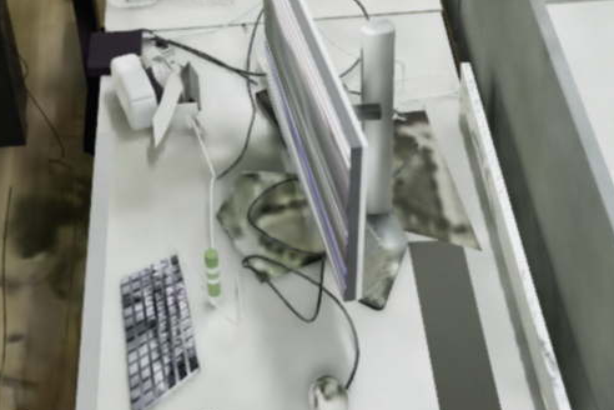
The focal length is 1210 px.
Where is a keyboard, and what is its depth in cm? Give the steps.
Position in the image: (172, 349)
Opposite edges: (124, 339), (193, 333)
Apparent size = sqrt((193 - 124)^2 + (339 - 333)^2) = 69 px
True size: about 11.8 cm
Distance = focal length * true size / apparent size = 1210 * 11.8 / 69 = 206.9 cm
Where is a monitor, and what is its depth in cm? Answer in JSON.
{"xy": [326, 116], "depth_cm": 185.7}
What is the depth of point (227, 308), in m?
2.142
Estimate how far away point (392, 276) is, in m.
2.145
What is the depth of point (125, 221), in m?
2.324
